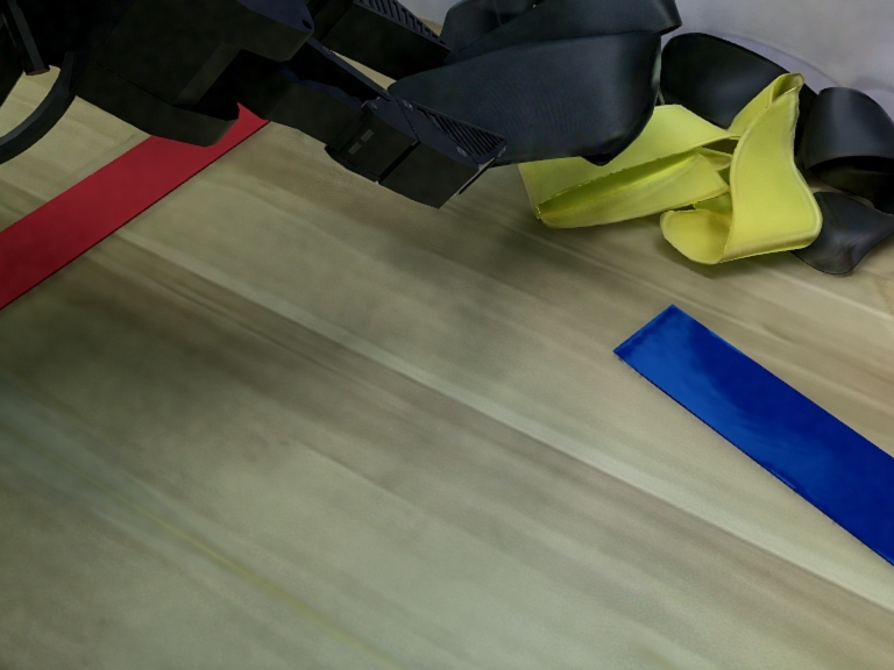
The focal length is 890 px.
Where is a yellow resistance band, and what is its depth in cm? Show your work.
Pixel: (659, 162)
Edge pixels: (543, 223), (793, 160)
Span in pixels = sqrt((793 - 543)**2 + (223 - 160)**2) = 258 px
Physical span ~ 15.3 cm
Distance = focal length * physical span / span in pixels = 890 * 15.3 / 258 = 52.8 cm
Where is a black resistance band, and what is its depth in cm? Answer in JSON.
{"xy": [849, 149], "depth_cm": 53.2}
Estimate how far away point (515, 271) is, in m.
0.497
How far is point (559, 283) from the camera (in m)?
0.493
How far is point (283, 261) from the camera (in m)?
0.494
